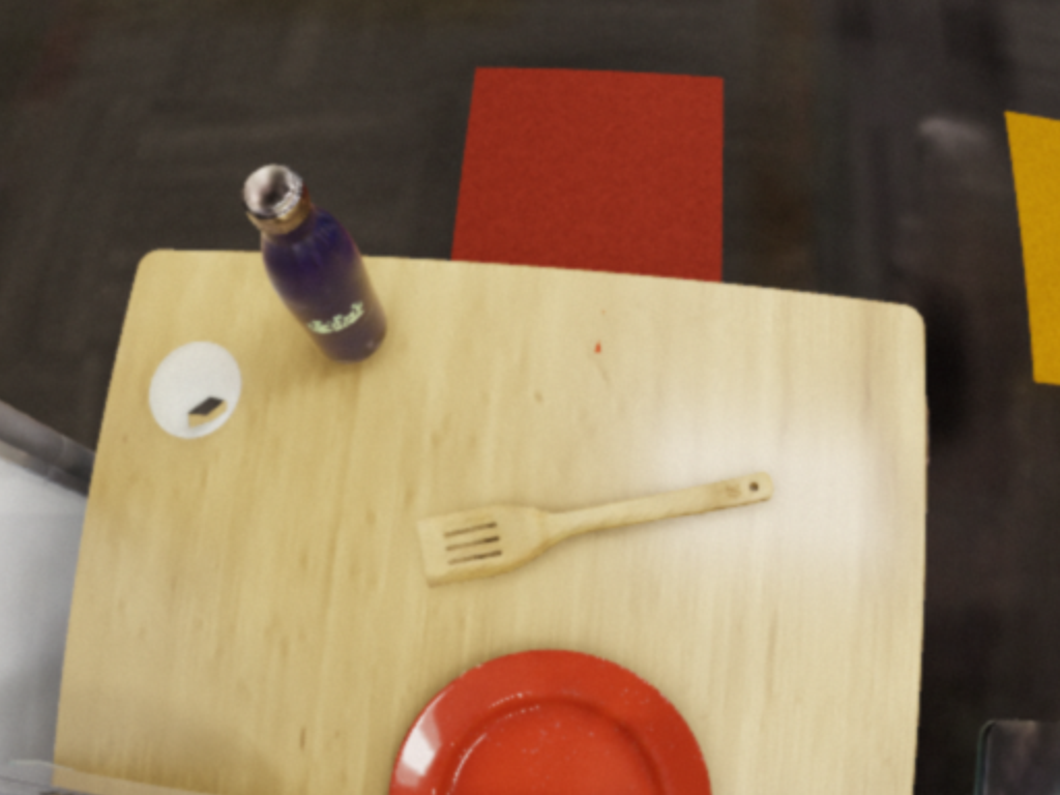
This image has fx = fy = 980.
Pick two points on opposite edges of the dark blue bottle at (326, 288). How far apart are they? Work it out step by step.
Actual size ~ 7.0 cm
Edge pixels: (287, 311), (366, 265)
Size in pixels = sqrt((366 - 287)**2 + (311 - 265)**2) = 91 px
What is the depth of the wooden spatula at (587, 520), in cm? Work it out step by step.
Actual size ~ 29.9 cm
Edge pixels: (422, 554), (772, 484)
Size in pixels = sqrt((772 - 422)**2 + (554 - 484)**2) = 357 px
Depth = focal length * actual size / size in pixels = 980 * 29.9 / 357 = 82.1 cm
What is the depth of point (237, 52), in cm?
188.4
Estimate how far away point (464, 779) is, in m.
0.770
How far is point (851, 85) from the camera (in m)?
1.846
